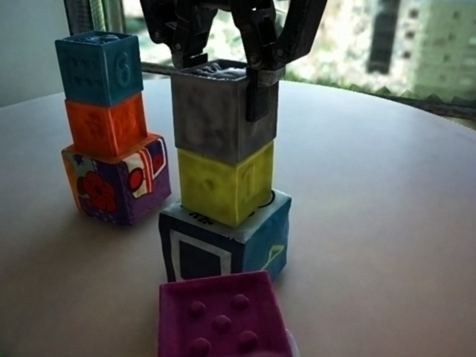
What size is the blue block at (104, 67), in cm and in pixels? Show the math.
Real size ≈ 7.5 cm
Edge pixels: (61, 76), (140, 61)
Size in pixels = sqrt((140 - 61)^2 + (76 - 61)^2) = 80 px
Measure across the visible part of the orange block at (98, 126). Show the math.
Real size ≈ 7.5 cm
Edge pixels: (70, 130), (145, 122)
Size in pixels = sqrt((145 - 70)^2 + (130 - 122)^2) = 75 px
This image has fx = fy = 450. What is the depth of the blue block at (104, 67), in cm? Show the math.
Distance = focal length * real size / size in pixels = 450 * 7.5 / 80 = 42.2 cm
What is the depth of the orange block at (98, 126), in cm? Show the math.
Distance = focal length * real size / size in pixels = 450 * 7.5 / 75 = 45.0 cm
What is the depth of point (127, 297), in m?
0.389
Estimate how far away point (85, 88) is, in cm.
42.7
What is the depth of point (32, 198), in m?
0.528
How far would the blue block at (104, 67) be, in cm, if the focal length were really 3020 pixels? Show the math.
Distance = focal length * real size / size in pixels = 3020 * 7.5 / 80 = 283.1 cm
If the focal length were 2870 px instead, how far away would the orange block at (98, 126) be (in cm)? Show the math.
Distance = focal length * real size / size in pixels = 2870 * 7.5 / 75 = 287.0 cm
